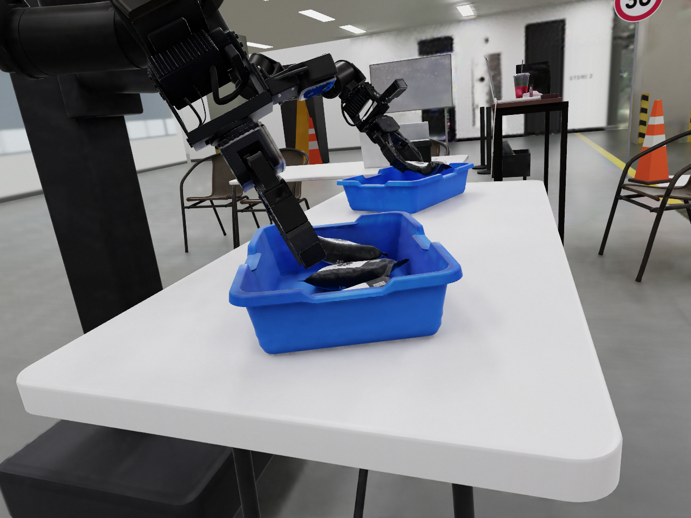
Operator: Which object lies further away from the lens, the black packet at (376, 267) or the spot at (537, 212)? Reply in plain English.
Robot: The spot at (537, 212) is further.
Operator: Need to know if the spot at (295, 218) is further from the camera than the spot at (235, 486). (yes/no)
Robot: no
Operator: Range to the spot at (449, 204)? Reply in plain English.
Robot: About 116.7 centimetres.
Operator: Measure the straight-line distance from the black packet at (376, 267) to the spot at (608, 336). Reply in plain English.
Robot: Just about 176.6 centimetres.
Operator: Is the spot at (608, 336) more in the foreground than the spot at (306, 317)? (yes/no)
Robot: no
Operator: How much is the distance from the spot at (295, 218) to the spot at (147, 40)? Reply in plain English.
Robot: Approximately 24.0 centimetres.
